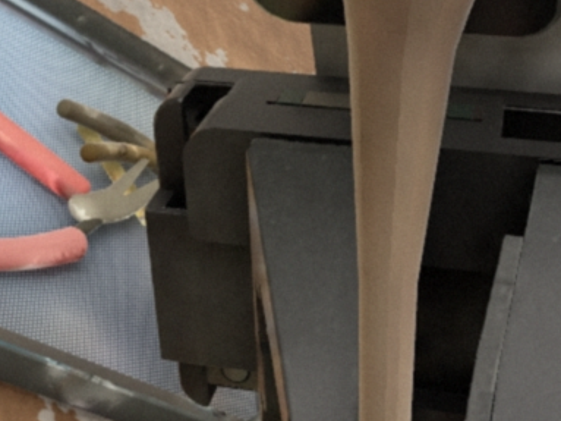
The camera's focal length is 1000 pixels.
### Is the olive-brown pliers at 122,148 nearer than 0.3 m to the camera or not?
No.

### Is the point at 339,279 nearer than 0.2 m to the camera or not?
Yes.

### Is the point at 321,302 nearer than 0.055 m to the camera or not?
No.

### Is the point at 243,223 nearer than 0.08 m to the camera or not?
No.

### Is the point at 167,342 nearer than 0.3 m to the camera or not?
Yes.

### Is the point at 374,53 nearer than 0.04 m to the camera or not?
No.

